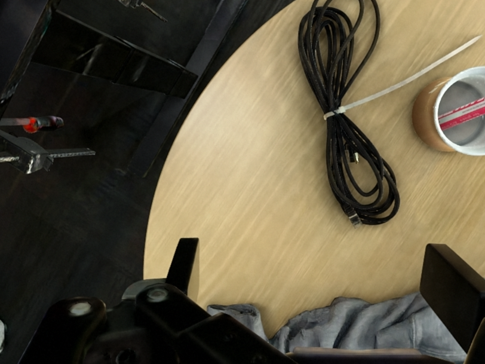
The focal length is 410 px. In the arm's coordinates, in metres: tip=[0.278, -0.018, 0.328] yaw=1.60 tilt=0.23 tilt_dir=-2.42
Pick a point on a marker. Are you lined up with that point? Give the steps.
Marker: pixel (456, 116)
Where the gripper would land: (301, 166)
Offset right in the picture ≈ 0.172 m
Offset up in the picture ≈ 0.068 m
Picture right, in the arm's axes = (cos(yaw), sin(yaw)) = (cos(1.60), sin(1.60)) = (-0.029, 1.000)
Picture up, in the arm's axes = (-sin(yaw), cos(yaw)) = (-1.000, -0.029)
Move = offset right × picture right + offset up × picture up = 0.172 × (-0.029, 1.000) + 0.068 × (-1.000, -0.029) = (-0.073, 0.170) m
Goal = tip + move = (0.278, -0.018) + (-0.073, 0.170) = (0.205, 0.152) m
Length of the move = √((-0.073)² + 0.170²) = 0.185 m
Lined up (within 0.02 m)? 0.185 ≥ 0.02, so no
